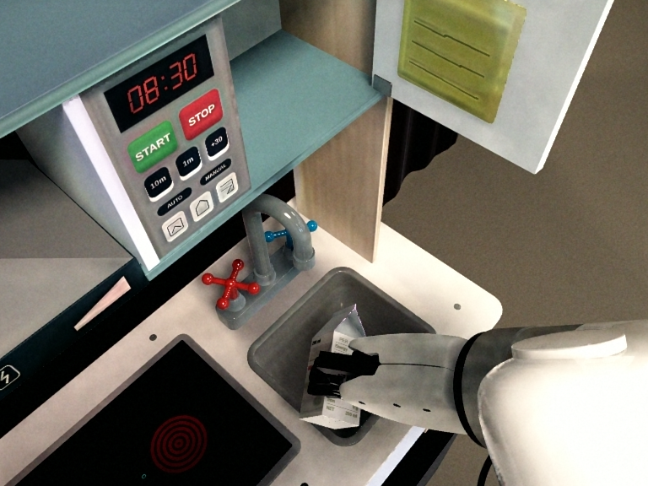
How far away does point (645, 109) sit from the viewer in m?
1.959

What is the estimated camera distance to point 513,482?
0.655ft

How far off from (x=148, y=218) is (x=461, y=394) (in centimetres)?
20.6

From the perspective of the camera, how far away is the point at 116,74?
23.9 cm

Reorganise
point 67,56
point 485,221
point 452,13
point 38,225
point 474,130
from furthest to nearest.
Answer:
point 485,221
point 474,130
point 452,13
point 38,225
point 67,56

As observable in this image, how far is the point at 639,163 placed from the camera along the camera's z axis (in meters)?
1.804

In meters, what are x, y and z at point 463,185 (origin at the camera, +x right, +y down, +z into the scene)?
(0.454, -0.188, 1.765)

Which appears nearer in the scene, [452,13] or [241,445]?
[452,13]

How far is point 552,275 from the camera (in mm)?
1555

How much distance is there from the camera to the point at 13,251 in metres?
0.274

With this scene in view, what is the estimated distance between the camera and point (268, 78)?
43.4cm

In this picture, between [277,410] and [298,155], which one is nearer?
[298,155]

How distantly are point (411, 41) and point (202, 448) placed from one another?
39.9 cm

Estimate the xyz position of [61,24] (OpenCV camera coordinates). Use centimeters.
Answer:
(-11.7, -9.7, 24.2)

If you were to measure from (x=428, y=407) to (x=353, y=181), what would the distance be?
0.276 metres

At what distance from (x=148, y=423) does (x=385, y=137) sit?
13.85 inches

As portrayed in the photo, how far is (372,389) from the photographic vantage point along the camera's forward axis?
35.2cm
